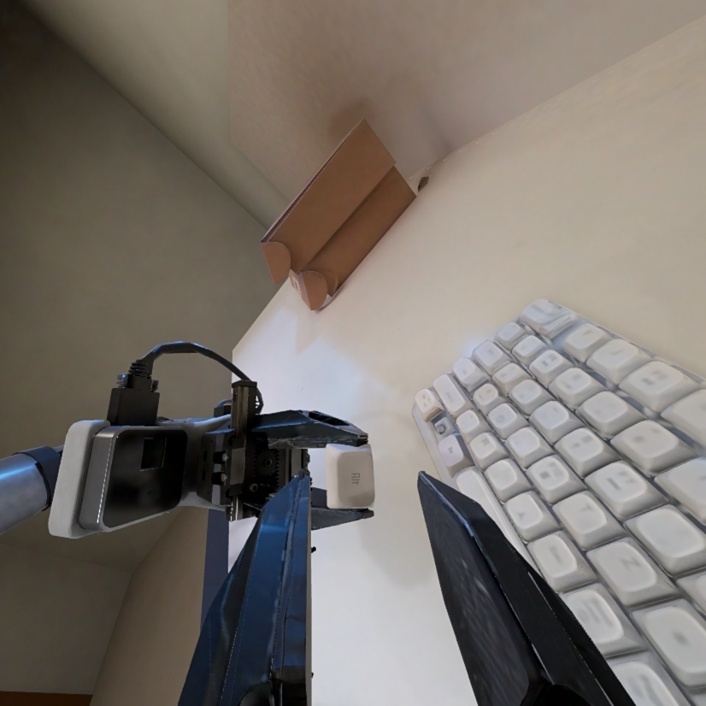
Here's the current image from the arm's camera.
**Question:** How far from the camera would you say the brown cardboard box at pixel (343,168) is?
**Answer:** Roughly 48.0 cm.

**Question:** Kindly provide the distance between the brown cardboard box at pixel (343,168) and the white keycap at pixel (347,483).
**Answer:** Roughly 52.0 cm.

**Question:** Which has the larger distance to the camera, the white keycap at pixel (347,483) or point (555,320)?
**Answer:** Point (555,320).

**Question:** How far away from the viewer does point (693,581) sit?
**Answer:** Roughly 9.9 cm.

